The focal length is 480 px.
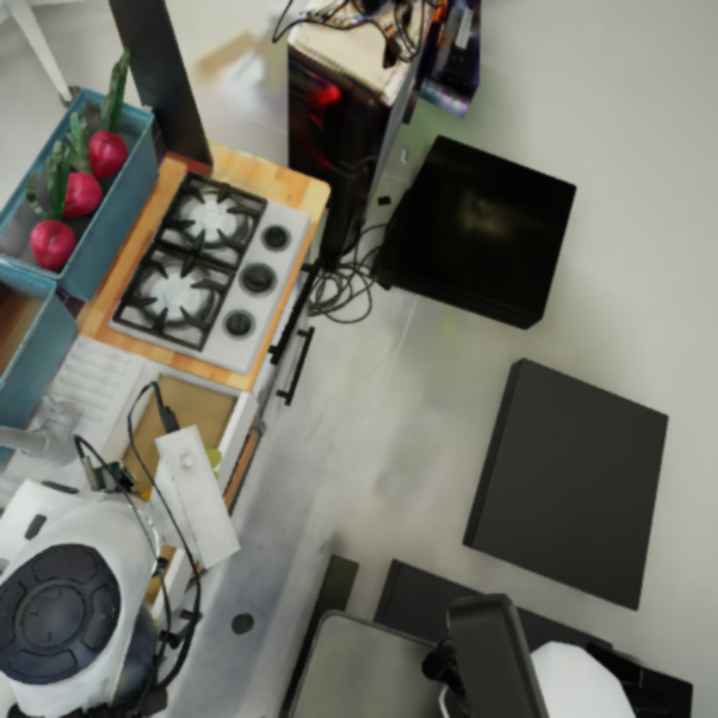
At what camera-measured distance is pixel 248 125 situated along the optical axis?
1537mm

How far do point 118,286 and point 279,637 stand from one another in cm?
89.4

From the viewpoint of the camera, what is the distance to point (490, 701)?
24.4 centimetres

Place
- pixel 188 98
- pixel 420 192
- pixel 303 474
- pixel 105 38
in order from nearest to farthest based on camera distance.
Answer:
pixel 188 98 < pixel 303 474 < pixel 420 192 < pixel 105 38

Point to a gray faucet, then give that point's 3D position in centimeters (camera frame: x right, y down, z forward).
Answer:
[6, 436], at (-38.1, 8.4, 52.3)

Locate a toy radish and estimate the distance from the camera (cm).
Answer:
(58, 246), 59.2 cm

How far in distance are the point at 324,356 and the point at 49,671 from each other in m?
1.109

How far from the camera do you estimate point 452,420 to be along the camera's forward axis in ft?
4.459

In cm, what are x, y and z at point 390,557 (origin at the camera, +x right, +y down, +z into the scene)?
(8.1, 50.7, 123.7)

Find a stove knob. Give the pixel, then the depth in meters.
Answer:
(255, 282), 0.748 meters

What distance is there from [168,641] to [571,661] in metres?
0.620

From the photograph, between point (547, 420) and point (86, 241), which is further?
point (547, 420)

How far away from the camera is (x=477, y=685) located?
247 millimetres

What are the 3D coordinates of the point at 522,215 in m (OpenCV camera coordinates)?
(0.493, -0.433, 1.460)

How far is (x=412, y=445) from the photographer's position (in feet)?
4.346

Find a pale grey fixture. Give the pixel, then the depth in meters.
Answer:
(59, 412), 0.630 meters

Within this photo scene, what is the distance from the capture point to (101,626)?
0.924ft

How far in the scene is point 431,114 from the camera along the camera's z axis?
5.398ft

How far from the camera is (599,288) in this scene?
60.75 inches

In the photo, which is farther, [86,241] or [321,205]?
[321,205]

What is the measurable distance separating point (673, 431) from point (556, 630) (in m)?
0.699
